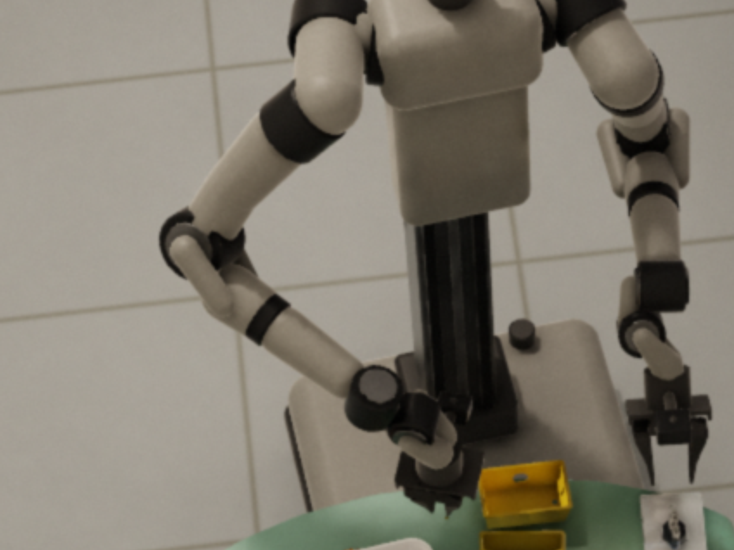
### From where this photo was taken, how far away is the yellow wall box at (x=532, y=507)?
~4.51 metres

### Depth to the spot at pixel (x=224, y=524), please.
~5.42 metres

### Work out whether the spot at pixel (x=319, y=16) or the spot at pixel (x=561, y=455) is the more distant one.
the spot at pixel (x=561, y=455)

### Between the white wall socket plate at (x=672, y=530) and the spot at pixel (x=328, y=191), which is nearer the lens?
the white wall socket plate at (x=672, y=530)

### Distance from the white wall socket plate at (x=672, y=530) to the yellow wall box at (x=532, y=507)?
~0.18 metres

### In this picture, how far from the camera is the spot at pixel (x=137, y=23)?
~5.97 metres

### For this image, determine the depth of the spot at pixel (x=191, y=248).
~4.30 metres

